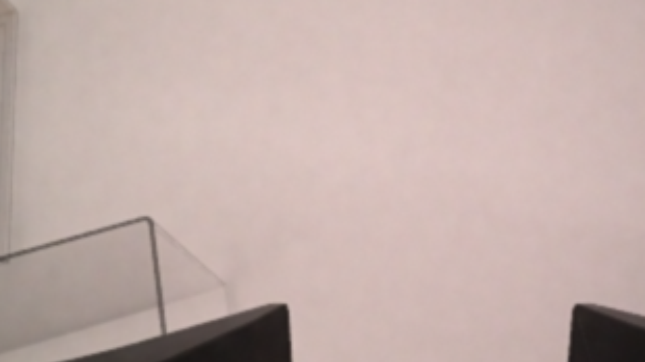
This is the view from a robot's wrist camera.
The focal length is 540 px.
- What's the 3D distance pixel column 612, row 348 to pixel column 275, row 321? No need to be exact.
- 4 centimeters.
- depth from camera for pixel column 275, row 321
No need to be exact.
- 7 centimeters.
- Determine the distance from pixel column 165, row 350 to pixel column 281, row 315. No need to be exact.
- 3 centimeters.
